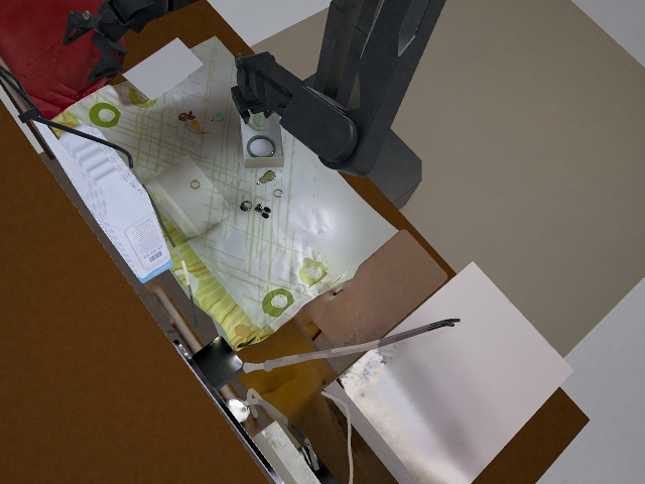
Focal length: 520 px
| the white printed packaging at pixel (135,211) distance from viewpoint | 0.78 m |
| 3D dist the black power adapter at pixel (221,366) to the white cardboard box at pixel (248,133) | 0.70 m |
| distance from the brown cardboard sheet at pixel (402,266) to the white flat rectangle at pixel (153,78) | 0.77 m |
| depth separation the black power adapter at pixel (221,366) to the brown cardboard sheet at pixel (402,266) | 0.41 m |
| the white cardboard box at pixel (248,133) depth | 1.32 m |
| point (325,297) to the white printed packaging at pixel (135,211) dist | 0.51 m |
